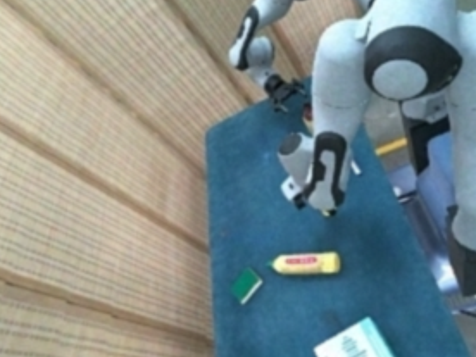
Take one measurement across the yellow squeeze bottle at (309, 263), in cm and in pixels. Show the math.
Physical span: about 21.5 cm
Edge pixels: (272, 263), (339, 263)
Span in pixels = 339 - 272 = 67 px
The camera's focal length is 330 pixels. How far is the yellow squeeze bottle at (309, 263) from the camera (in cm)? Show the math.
Distance = focal length * physical span / span in pixels = 330 * 21.5 / 67 = 105.9 cm
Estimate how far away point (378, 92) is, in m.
0.458
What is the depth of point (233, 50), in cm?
124.2
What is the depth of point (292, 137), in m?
0.821
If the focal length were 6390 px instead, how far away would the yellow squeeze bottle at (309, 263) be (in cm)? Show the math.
Distance = focal length * physical span / span in pixels = 6390 * 21.5 / 67 = 2050.5 cm
